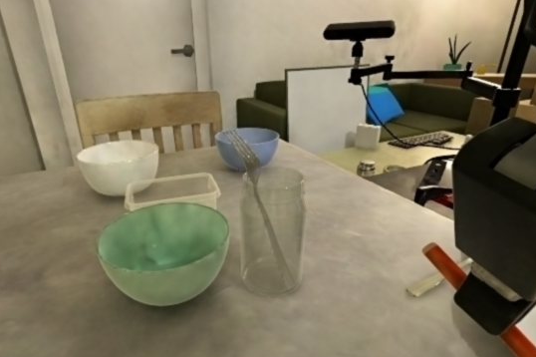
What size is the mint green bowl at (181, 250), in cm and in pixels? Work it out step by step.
Actual size ≈ 14.1 cm
Edge pixels: (97, 254), (225, 254)
Apparent size = 225 - 97 = 128 px
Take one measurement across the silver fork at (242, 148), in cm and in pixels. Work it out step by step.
Actual size ≈ 5.9 cm
Edge pixels: (234, 133), (259, 177)
Apparent size = sqrt((259 - 234)^2 + (177 - 133)^2) = 51 px
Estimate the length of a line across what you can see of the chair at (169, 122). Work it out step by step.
Actual size ≈ 41.3 cm
Edge pixels: (78, 128), (222, 119)
Apparent size = sqrt((222 - 78)^2 + (128 - 119)^2) = 144 px
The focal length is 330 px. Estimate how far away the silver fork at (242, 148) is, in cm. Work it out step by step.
Distance from the camera = focal length * actual size / apparent size = 330 * 5.9 / 51 = 38.2 cm
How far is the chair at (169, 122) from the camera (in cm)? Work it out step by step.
Distance from the camera = focal length * actual size / apparent size = 330 * 41.3 / 144 = 94.6 cm
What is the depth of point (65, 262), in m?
0.450
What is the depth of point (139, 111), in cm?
95.3
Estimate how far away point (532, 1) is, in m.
0.106
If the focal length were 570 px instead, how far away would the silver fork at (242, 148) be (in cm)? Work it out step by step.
Distance from the camera = focal length * actual size / apparent size = 570 * 5.9 / 51 = 65.9 cm
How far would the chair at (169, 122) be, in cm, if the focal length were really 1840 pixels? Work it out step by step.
Distance from the camera = focal length * actual size / apparent size = 1840 * 41.3 / 144 = 527.7 cm
